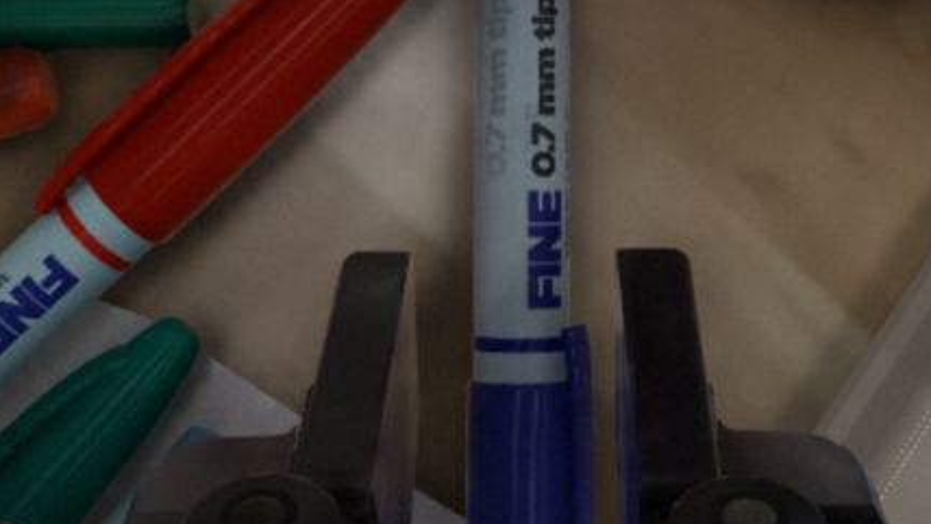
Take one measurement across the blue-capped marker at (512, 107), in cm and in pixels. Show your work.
Real span ≈ 1.0 cm
Edge pixels: (474, 107), (569, 107)
Span in pixels = 569 − 474 = 95 px
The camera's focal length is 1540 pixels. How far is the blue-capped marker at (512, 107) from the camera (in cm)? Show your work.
Depth = focal length × real span ÷ span in pixels = 1540 × 1.0 ÷ 95 = 16.2 cm
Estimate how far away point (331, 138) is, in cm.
17.7
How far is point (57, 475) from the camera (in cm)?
16.1
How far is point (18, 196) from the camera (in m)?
0.176
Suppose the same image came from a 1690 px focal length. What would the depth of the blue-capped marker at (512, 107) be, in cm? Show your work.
Depth = focal length × real span ÷ span in pixels = 1690 × 1.0 ÷ 95 = 17.8 cm
